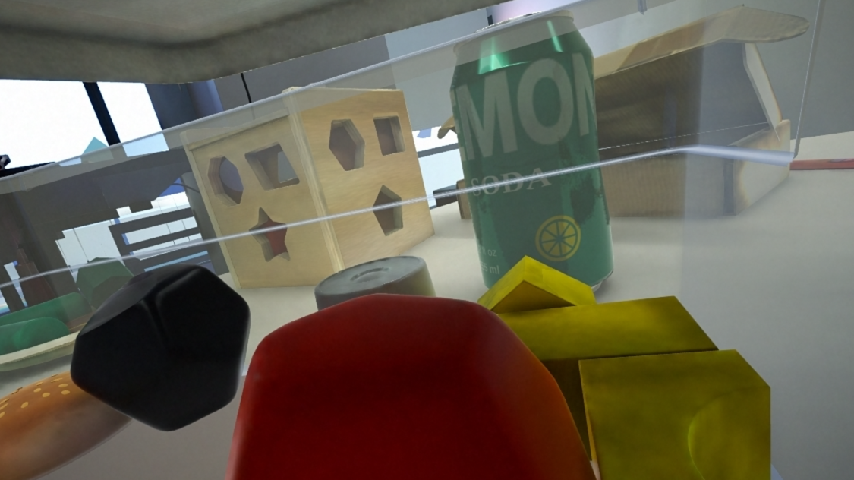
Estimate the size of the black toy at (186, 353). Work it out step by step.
True size ≈ 5.8 cm
Edge pixels: (102, 303), (239, 385)
Size in pixels = √((239 − 102)² + (385 − 303)²) = 160 px
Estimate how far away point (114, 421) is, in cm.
15.8
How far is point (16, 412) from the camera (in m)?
0.151
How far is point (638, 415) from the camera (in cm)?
6.8
